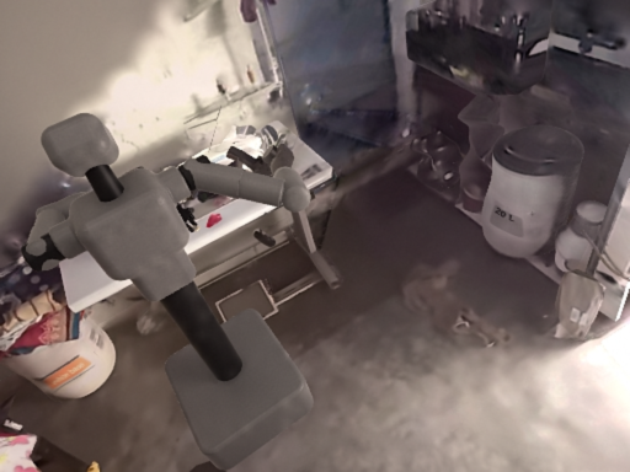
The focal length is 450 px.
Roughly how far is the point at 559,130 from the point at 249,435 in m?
1.836

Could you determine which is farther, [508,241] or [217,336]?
[508,241]

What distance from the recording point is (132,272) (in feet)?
4.245

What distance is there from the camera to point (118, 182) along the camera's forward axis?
1233mm

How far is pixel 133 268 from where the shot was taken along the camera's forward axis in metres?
1.289

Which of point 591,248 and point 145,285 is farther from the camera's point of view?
point 591,248

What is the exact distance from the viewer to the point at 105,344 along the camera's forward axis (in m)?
2.294

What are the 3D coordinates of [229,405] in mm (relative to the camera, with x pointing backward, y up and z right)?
(-1811, -675, -341)

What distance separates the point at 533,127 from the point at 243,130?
1301 millimetres

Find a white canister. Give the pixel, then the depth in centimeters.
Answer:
[526,200], 200.5 centimeters

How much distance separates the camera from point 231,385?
1.869 metres

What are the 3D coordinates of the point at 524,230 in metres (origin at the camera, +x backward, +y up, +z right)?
(-2.134, 0.026, 0.986)

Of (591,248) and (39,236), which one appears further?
(591,248)

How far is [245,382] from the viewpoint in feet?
6.119

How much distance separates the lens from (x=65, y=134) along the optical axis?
1094mm

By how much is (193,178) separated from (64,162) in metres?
0.335

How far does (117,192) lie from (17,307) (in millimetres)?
1076

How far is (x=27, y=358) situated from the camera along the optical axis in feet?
6.460
